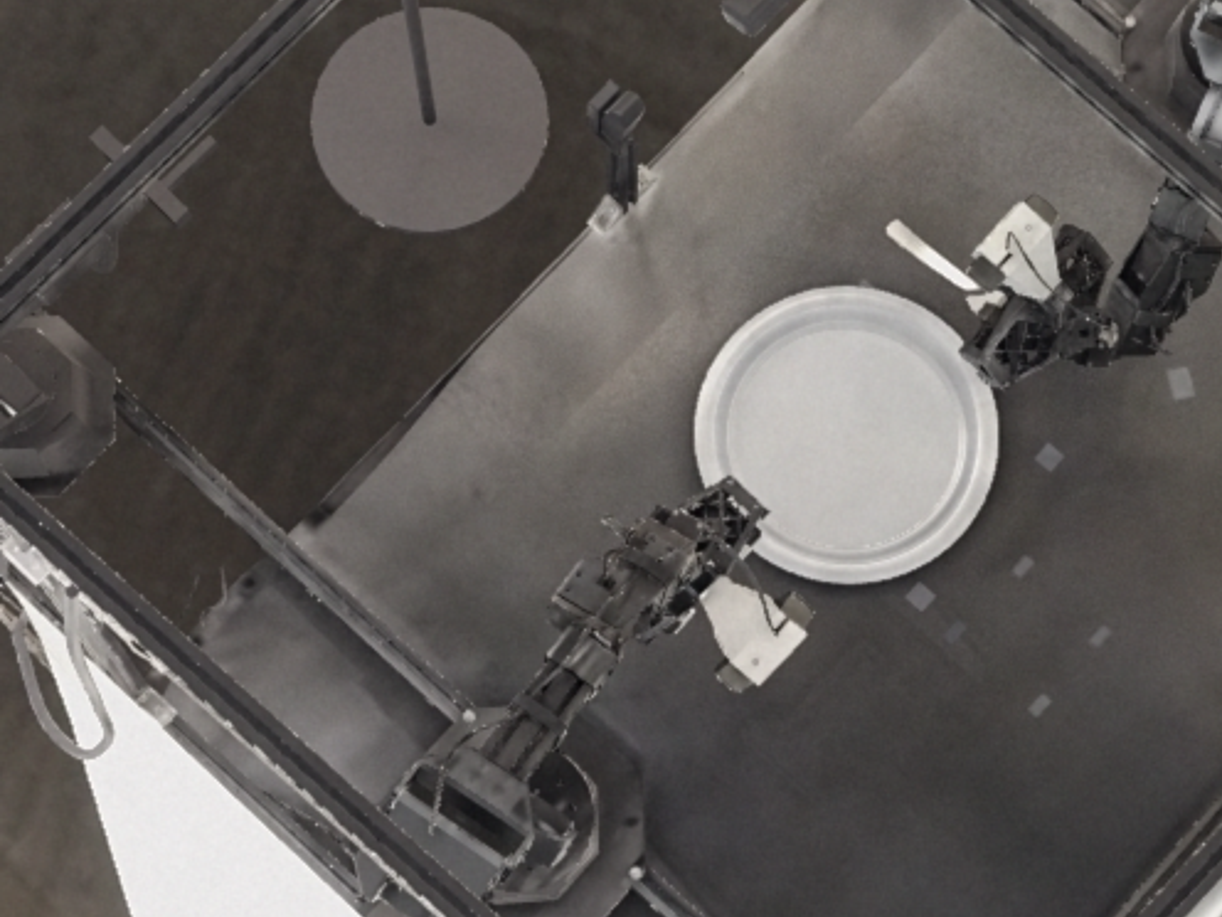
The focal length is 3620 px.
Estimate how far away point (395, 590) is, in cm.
309.4
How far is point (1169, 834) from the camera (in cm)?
306.8
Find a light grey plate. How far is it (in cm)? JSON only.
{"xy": [851, 427], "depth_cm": 314.8}
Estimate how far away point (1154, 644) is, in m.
3.11
